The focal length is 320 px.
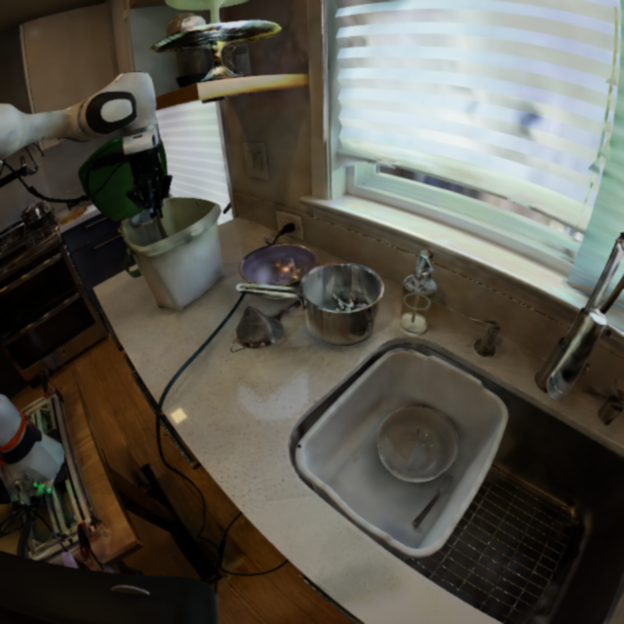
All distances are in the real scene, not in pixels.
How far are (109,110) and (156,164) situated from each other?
6.89 inches

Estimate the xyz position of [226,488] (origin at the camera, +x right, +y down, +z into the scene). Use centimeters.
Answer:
(-13.3, 27.5, 43.5)

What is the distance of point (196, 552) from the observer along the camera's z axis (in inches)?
36.19

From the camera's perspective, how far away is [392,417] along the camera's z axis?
693mm

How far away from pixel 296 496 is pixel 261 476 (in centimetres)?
6.5

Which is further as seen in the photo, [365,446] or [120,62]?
[120,62]

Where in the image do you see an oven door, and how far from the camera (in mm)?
(58, 343), 1701 mm

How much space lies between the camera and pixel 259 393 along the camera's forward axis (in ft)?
1.90

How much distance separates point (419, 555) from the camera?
360 millimetres

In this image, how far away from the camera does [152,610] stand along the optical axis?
0.07m

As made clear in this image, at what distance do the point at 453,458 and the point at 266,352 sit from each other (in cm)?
46.2

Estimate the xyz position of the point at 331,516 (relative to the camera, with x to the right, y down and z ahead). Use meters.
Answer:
(0.029, 0.296, 0.399)

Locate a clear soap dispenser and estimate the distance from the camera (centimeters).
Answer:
(414,320), 65.2 centimeters

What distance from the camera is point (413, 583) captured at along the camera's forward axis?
0.31 metres

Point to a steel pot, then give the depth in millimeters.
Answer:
[363,289], 729 millimeters

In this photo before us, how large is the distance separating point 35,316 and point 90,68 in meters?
1.69

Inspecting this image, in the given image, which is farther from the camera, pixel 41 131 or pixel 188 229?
pixel 188 229

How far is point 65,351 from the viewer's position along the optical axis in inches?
69.30

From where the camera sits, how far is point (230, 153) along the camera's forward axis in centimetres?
107.0

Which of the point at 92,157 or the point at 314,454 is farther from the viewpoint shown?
the point at 92,157
